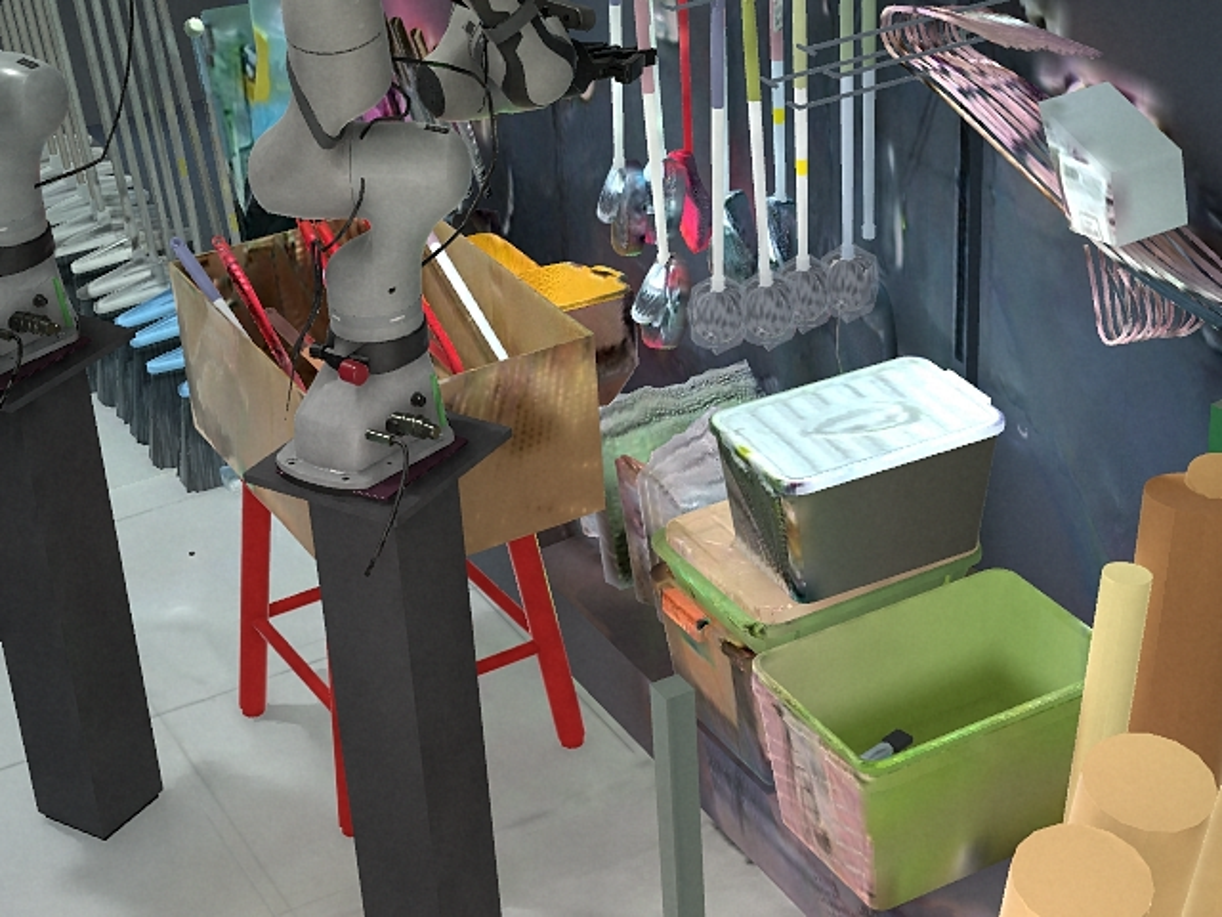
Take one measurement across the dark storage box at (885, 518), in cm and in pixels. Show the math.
Actual span ≈ 32.6 cm
Edges: (733, 522), (981, 517)
Span in the image = √((981 − 733)² + (522 − 517)²) = 248 px
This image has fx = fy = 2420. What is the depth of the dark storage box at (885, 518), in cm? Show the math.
Depth = focal length × actual span / span in the image = 2420 × 32.6 / 248 = 318.1 cm
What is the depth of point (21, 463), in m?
3.186
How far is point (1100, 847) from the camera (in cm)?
155.5
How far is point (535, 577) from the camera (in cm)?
348.9
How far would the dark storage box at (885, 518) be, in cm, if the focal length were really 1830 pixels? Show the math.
Depth = focal length × actual span / span in the image = 1830 × 32.6 / 248 = 240.6 cm
